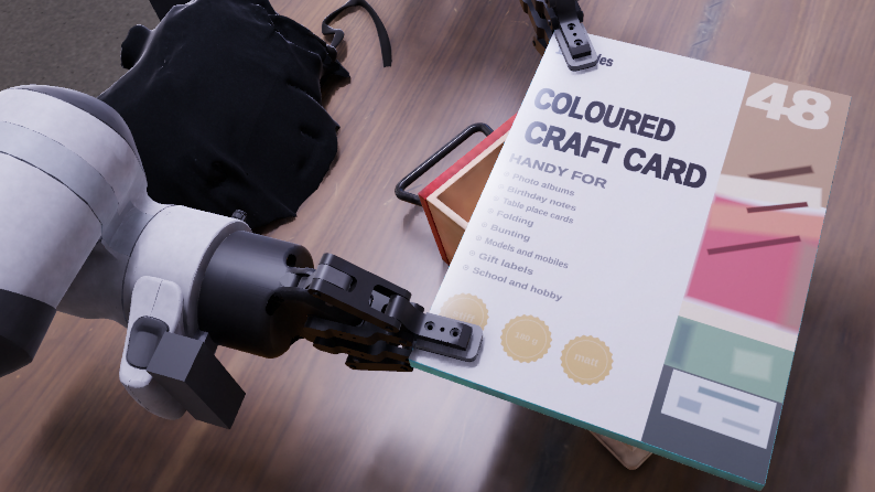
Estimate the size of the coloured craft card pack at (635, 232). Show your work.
True size ≈ 21.4 cm
Edges: (488, 180), (807, 294)
Size in the image = sqrt((807 - 488)^2 + (294 - 180)^2) = 339 px
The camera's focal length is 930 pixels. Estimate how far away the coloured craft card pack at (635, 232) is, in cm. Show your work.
Depth = focal length * true size / size in the image = 930 * 21.4 / 339 = 58.7 cm
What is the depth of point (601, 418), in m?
0.536
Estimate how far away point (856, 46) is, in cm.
85.5
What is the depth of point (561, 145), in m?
0.642
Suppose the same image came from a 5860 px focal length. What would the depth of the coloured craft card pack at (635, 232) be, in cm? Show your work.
Depth = focal length * true size / size in the image = 5860 * 21.4 / 339 = 369.9 cm
